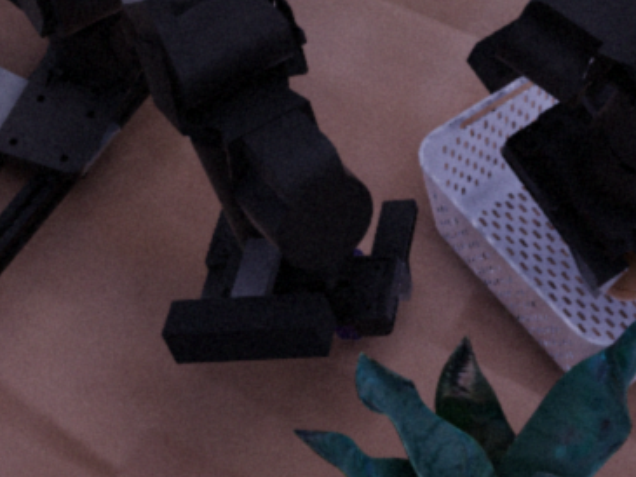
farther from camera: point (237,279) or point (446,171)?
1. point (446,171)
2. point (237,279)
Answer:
1. point (446,171)
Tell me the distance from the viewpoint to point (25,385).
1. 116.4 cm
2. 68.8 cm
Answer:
1. 116.4 cm
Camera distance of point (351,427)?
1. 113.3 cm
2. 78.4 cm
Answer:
1. 113.3 cm
